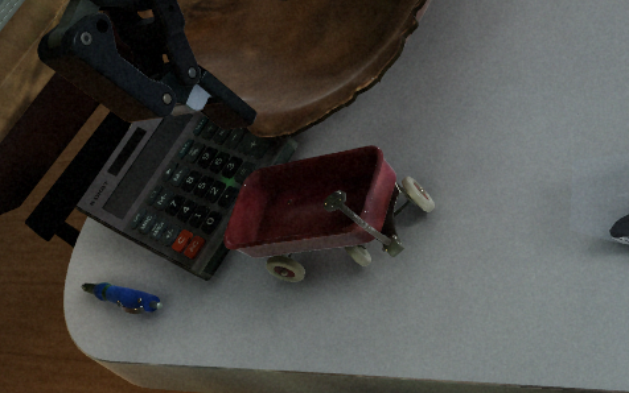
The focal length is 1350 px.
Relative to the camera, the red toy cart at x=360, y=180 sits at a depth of 69.7 cm.
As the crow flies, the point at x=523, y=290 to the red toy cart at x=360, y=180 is 11.9 cm.
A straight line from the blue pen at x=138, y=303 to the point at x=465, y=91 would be 23.3 cm long.
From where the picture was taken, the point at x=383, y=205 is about 66.7 cm away.
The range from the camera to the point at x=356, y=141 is 76.1 cm.
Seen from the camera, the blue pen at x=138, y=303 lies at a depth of 79.7 cm.
